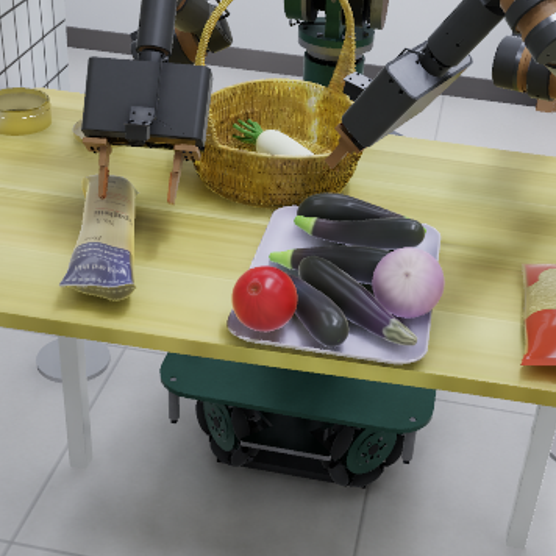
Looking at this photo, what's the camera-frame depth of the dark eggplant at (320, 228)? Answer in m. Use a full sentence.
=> Looking through the camera, the dark eggplant at (320, 228) is about 1.21 m away.
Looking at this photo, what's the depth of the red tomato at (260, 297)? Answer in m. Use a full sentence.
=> Looking through the camera, the red tomato at (260, 297) is about 1.01 m away.
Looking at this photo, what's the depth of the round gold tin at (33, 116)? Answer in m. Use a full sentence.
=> Looking through the camera, the round gold tin at (33, 116) is about 1.45 m away.
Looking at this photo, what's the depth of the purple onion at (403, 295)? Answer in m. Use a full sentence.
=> Looking through the camera, the purple onion at (403, 295) is about 1.07 m away.
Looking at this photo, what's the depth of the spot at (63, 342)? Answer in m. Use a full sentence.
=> Looking through the camera, the spot at (63, 342) is about 1.76 m away.
